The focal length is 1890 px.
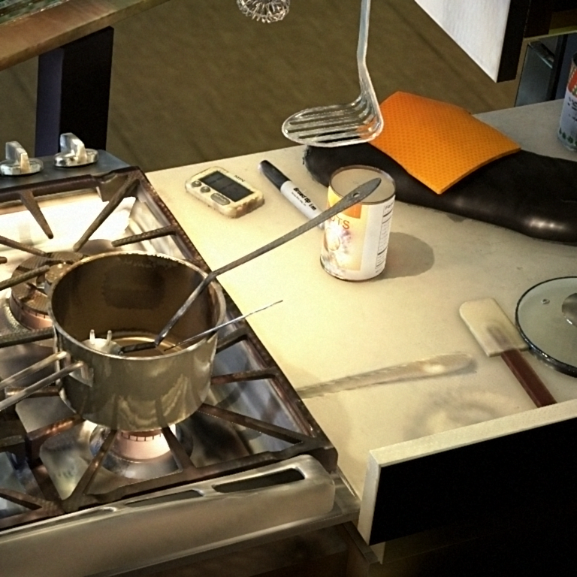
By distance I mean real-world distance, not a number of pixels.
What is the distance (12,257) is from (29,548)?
56.6cm

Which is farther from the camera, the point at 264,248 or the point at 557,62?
the point at 557,62

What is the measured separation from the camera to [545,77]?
267.0cm

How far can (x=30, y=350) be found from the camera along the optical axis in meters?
2.020

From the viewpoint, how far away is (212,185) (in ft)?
7.325

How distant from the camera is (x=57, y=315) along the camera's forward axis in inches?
72.76

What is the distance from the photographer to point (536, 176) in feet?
7.365

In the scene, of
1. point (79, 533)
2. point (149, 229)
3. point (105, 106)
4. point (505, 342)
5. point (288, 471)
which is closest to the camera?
point (79, 533)

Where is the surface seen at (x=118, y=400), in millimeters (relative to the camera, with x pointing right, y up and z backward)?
(-161, -106, -1787)

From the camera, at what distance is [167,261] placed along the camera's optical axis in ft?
6.174

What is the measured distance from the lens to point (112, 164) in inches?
87.53

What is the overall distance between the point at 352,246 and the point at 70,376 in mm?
425

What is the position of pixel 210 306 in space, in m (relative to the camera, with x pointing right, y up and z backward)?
(-0.077, -0.018, -1.863)

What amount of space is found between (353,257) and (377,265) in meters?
0.035

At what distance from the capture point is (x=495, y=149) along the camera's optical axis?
226.7 centimetres

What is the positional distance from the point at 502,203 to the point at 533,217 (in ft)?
0.130

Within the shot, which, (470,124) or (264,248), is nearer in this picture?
(264,248)
